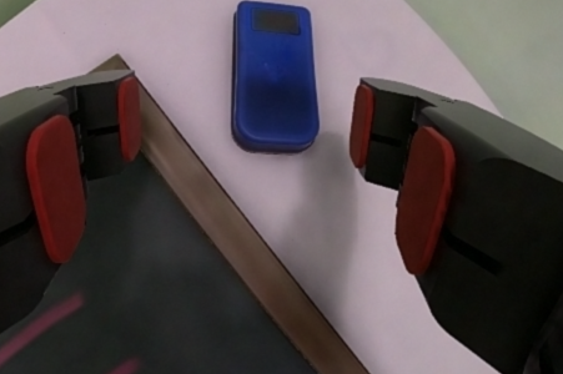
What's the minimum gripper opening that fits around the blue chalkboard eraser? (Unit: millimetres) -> 55
